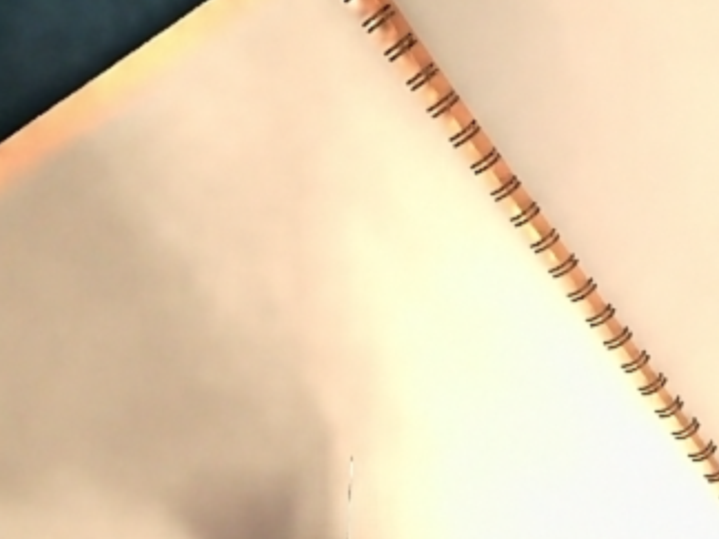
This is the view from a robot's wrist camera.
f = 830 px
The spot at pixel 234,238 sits 0.18 m from the camera.
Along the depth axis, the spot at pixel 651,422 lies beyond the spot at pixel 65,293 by 0.05 m.
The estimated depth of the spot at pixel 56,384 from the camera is 0.16 m.
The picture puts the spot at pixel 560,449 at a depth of 0.20 m.
